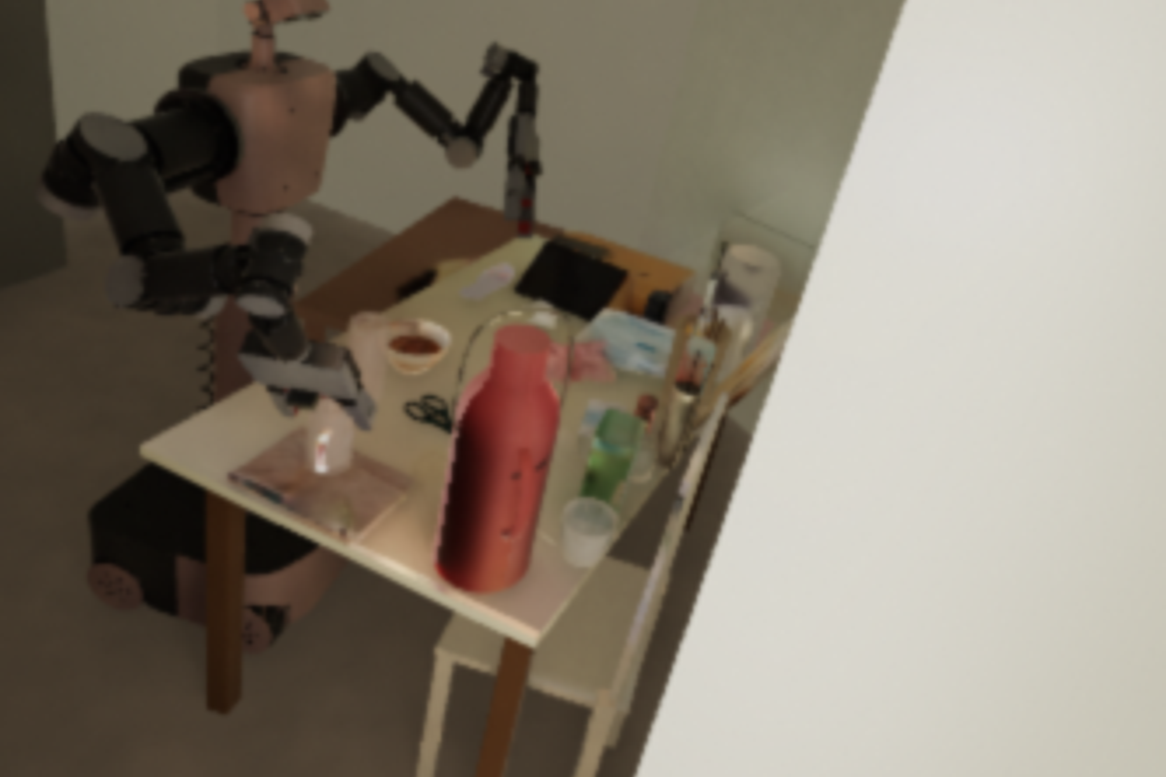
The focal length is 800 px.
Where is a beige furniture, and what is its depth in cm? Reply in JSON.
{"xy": [593, 642], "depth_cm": 157.6}
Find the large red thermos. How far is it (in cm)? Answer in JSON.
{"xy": [502, 477], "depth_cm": 114.6}
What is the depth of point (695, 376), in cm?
162.7
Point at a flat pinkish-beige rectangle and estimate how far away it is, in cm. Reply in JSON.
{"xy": [285, 474], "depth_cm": 134.7}
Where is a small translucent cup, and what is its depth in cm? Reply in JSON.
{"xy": [586, 544], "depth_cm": 129.9}
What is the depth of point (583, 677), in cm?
150.1
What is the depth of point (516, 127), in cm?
190.1
